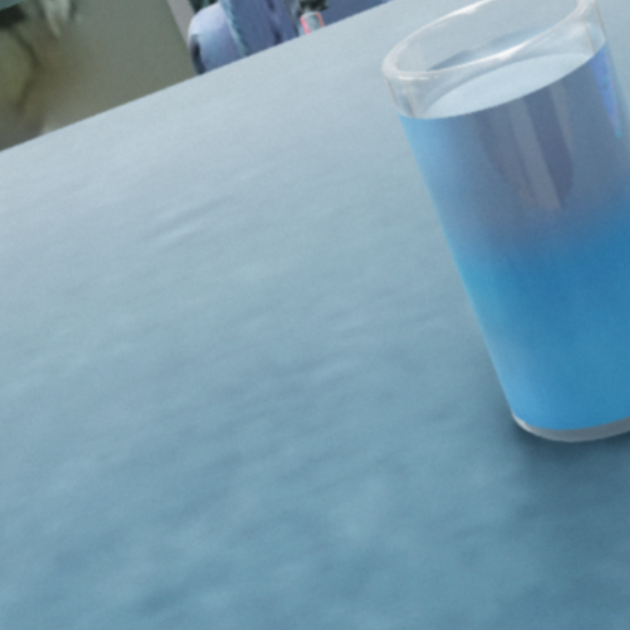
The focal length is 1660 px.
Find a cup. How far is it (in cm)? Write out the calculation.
Position in the image: (517, 172)
Edges: (477, 3), (620, 432)
Span in pixels = sqrt((620 - 477)^2 + (432 - 3)^2) = 452 px
Actual span ≈ 11.5 cm
Depth = focal length * actual span / span in pixels = 1660 * 11.5 / 452 = 42.2 cm
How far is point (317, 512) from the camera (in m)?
0.44
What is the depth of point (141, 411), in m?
0.54
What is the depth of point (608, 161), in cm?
39.6
